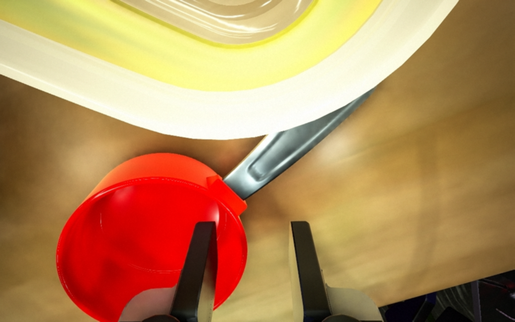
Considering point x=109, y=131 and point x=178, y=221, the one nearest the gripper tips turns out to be point x=178, y=221.
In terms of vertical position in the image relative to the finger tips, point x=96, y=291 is further down.
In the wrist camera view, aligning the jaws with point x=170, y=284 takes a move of 4 centimeters left and 3 centimeters down.
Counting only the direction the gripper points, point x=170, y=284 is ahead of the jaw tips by 1 centimeter.
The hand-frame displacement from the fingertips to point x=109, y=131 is 6 centimeters left, 3 centimeters up and 3 centimeters forward.
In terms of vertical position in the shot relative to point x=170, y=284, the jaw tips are further up.
